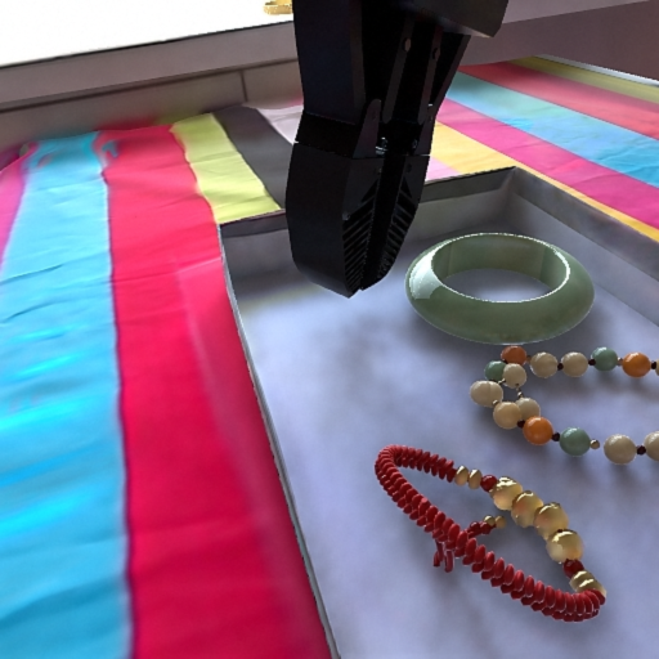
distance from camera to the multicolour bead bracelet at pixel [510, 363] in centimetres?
20.7
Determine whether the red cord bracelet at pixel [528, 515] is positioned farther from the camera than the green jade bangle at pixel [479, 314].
no
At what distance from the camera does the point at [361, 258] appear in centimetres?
22.4
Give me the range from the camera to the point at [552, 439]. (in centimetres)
18.3
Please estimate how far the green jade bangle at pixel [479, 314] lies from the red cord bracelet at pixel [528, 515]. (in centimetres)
8.8
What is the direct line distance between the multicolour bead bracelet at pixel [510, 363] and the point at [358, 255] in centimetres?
7.3
